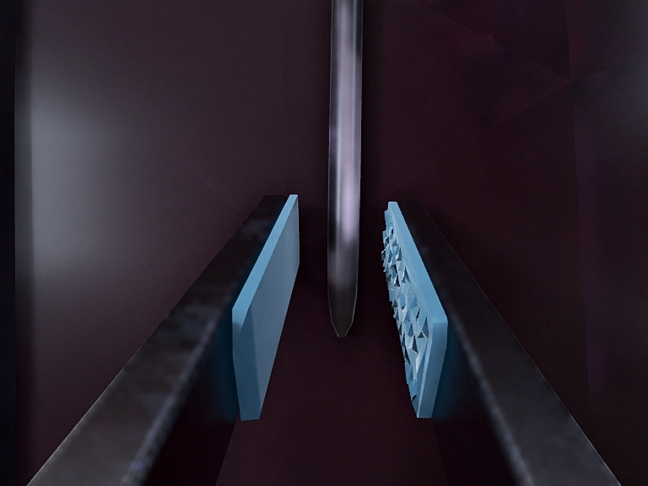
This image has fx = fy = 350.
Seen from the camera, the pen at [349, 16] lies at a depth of 9.7 cm.
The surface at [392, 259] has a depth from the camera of 7.9 cm.
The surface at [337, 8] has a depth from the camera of 9.8 cm.
